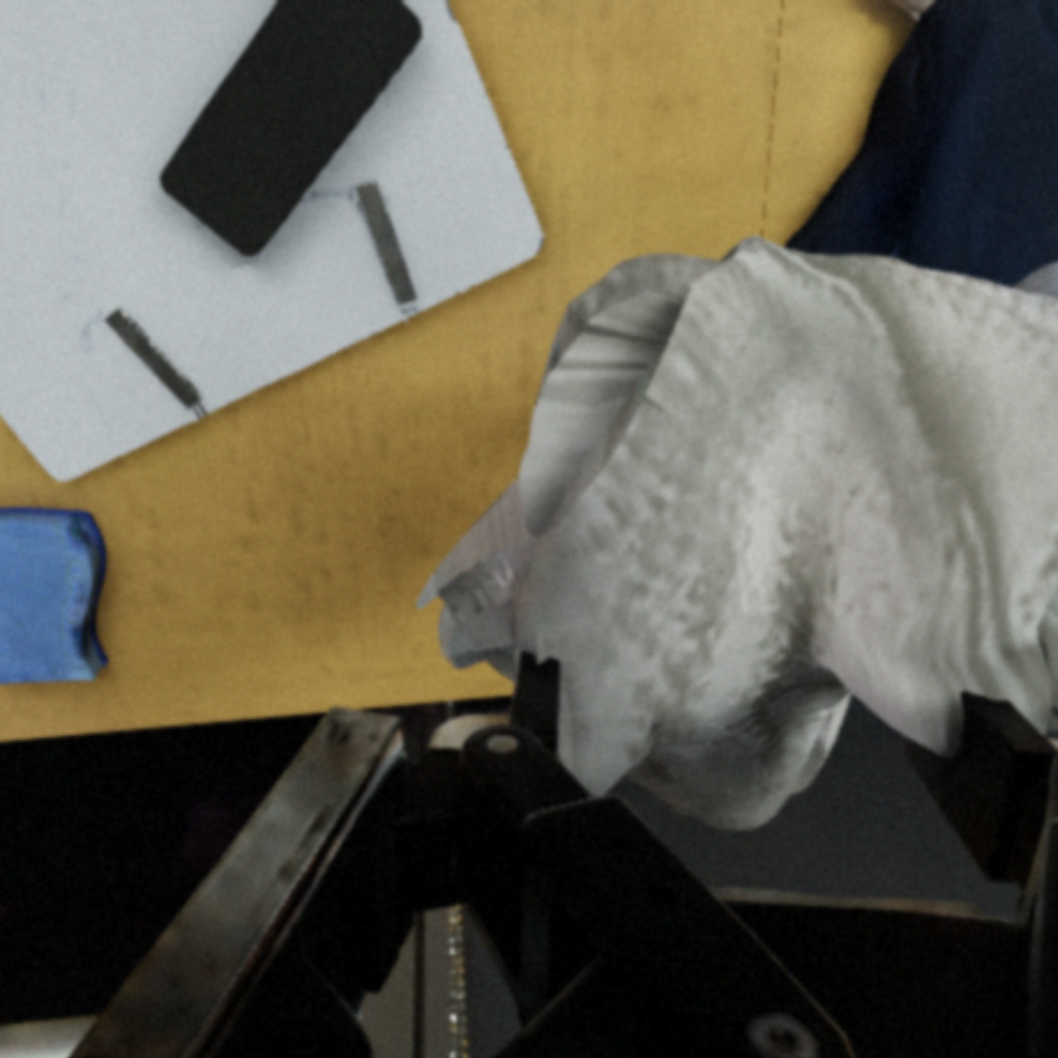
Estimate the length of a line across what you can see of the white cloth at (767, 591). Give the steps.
Physical span ≈ 11.5 cm
Edges: (699, 818), (869, 256)
Span in pixels = √((869 - 699)² + (818 - 256)²) = 587 px
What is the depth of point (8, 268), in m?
0.425
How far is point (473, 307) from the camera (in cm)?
45.9
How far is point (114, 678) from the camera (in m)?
0.557
